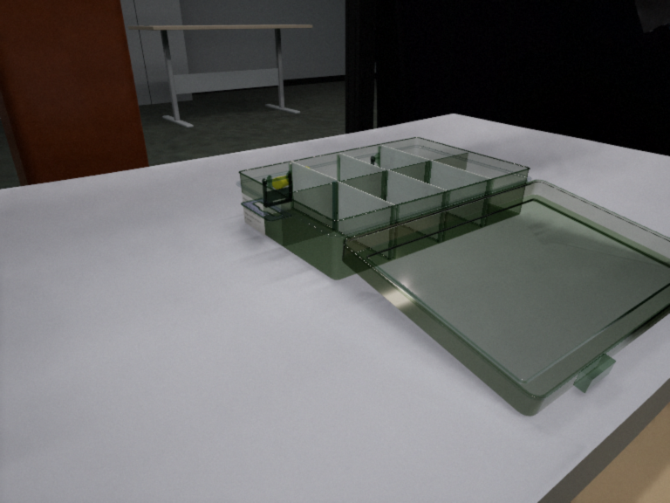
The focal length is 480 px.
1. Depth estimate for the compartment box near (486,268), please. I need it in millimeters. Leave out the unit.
283
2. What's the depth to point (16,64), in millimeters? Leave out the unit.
504
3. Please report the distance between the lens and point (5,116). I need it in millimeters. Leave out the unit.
550
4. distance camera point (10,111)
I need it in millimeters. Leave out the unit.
520
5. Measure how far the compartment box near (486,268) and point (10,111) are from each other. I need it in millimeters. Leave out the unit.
526
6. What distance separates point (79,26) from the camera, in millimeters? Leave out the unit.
527
